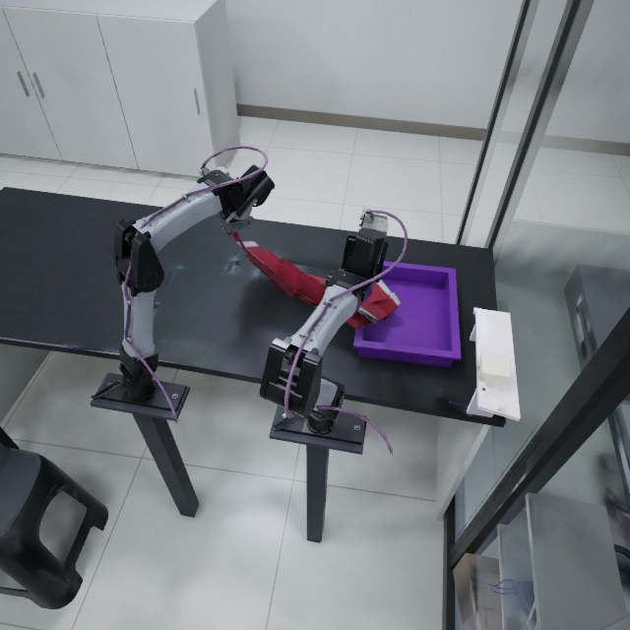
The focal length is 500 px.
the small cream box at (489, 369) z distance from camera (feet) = 3.9
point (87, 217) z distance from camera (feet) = 5.9
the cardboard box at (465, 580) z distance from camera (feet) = 4.7
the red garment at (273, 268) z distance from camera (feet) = 4.8
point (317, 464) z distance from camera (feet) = 4.3
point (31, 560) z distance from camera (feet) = 4.7
